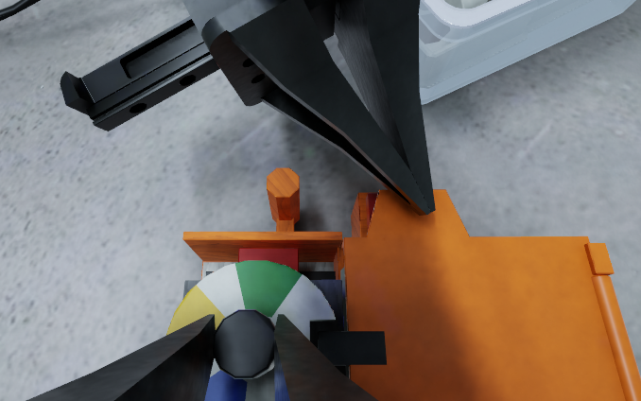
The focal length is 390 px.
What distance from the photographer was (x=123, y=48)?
23.5 centimetres

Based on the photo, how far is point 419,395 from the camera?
11.4cm

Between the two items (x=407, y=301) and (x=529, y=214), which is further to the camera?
(x=529, y=214)

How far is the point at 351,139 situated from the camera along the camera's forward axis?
12.1 cm

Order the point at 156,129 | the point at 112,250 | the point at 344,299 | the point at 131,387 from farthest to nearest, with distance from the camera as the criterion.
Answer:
the point at 156,129
the point at 112,250
the point at 344,299
the point at 131,387

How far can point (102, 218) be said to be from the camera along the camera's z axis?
190mm

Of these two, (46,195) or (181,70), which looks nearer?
(181,70)

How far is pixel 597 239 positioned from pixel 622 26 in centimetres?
15.1

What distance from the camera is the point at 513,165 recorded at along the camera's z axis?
0.213 m

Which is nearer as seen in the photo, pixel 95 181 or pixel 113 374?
pixel 113 374

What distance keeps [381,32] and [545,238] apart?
8.8 cm

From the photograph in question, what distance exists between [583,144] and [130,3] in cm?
28.7

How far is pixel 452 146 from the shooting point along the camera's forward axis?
0.711 feet

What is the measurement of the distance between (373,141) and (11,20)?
263 millimetres

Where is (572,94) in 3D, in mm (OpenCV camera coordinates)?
(145, -61, 234)

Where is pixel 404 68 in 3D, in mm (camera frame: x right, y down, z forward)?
(25, -40, 120)

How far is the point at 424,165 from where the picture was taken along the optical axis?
12.4 centimetres

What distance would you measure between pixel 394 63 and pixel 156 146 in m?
0.144

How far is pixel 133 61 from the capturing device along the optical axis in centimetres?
13.4

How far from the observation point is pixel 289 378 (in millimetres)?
62

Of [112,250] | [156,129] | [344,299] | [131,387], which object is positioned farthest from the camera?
[156,129]

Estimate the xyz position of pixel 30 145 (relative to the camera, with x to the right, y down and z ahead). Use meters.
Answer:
(-0.160, -0.030, 0.205)

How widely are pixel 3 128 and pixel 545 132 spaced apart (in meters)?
0.303
